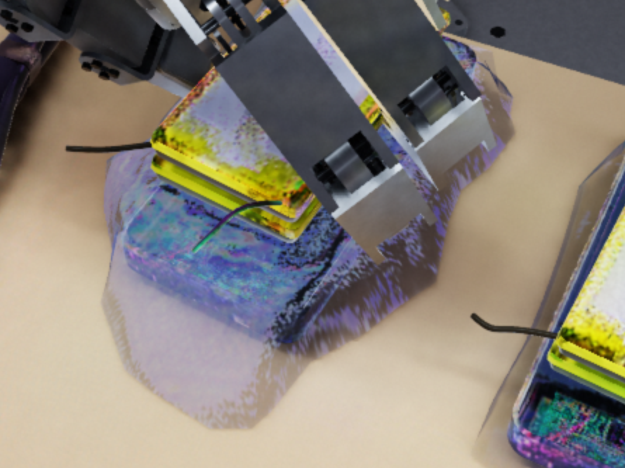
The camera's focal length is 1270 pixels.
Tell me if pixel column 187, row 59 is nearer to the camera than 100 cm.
Yes.

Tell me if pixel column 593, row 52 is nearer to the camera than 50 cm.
No.

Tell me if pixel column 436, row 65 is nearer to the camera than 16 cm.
No.

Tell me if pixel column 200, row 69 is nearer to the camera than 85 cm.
Yes.

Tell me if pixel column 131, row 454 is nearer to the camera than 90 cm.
Yes.

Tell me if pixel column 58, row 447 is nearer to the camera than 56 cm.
Yes.

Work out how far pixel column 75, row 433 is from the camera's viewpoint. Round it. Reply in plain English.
43 cm.

